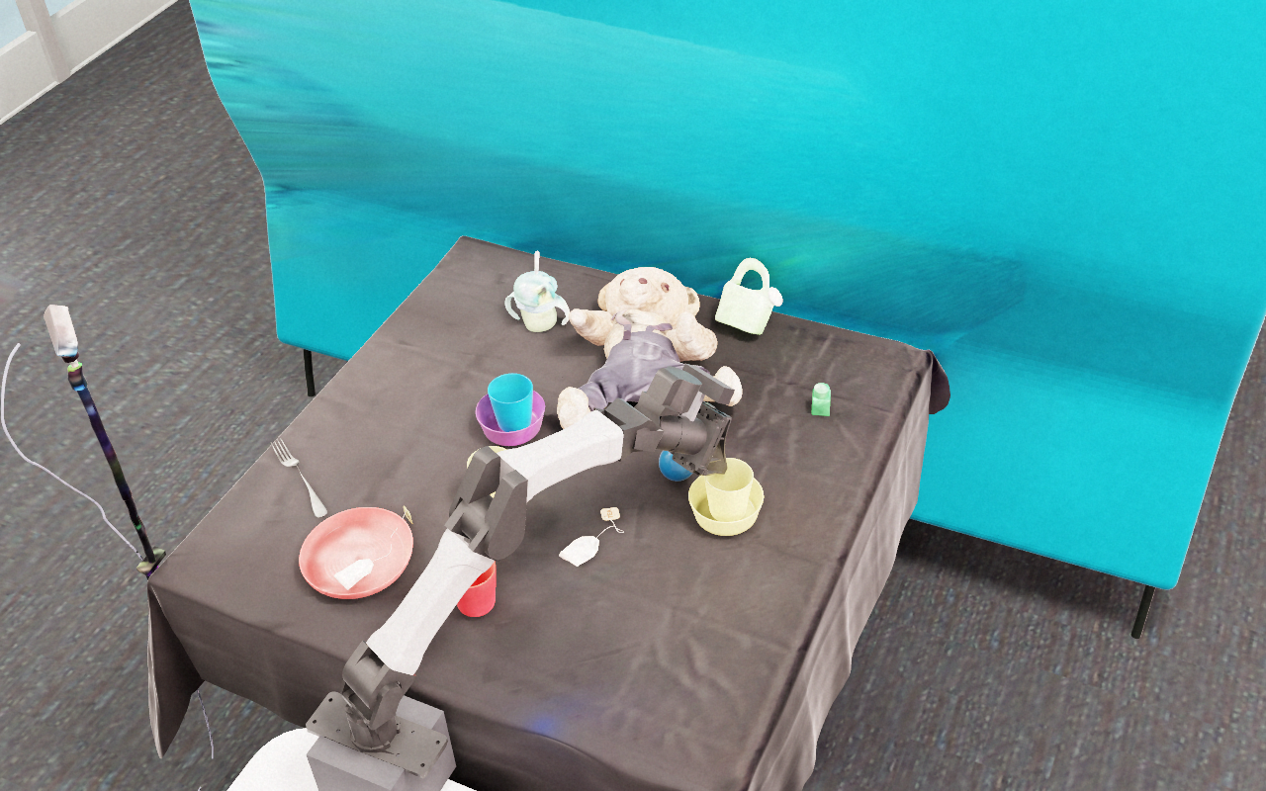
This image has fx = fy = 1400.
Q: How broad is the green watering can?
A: around 0.10 m
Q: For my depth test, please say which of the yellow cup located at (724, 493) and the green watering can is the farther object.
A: the green watering can
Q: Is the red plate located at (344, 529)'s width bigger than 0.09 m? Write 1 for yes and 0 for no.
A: 1
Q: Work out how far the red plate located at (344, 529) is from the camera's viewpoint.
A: around 2.25 m
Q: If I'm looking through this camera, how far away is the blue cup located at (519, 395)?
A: around 2.41 m
